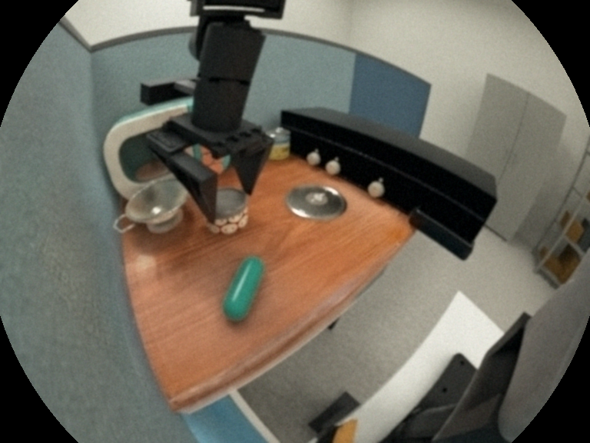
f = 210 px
What's the depth to the point at column 428, row 377? Answer in cm. Just the number.
Answer:
14.8
How far is it from the silver container located at column 160, row 206 over to the teal capsule-shaped toy located at column 238, row 294? Answer in cm. Just the number.
Answer:
21.8
How far away does the point at column 280, row 331 sit from the point where this was shot? Answer in cm. Just the number.
Answer:
17.7
I'm trying to figure out if the teal capsule-shaped toy located at column 238, row 294 or the silver cover located at column 315, row 198 is closer to the camera. Which?
Answer:
teal capsule-shaped toy
Let me know the depth of the silver container located at column 160, row 206. Answer in cm. Just the number.
Answer:
29.2
Tell me the distance between the camera and the small lidded container located at column 217, row 228. Answer in cm. Just the number.
Answer:
26.6
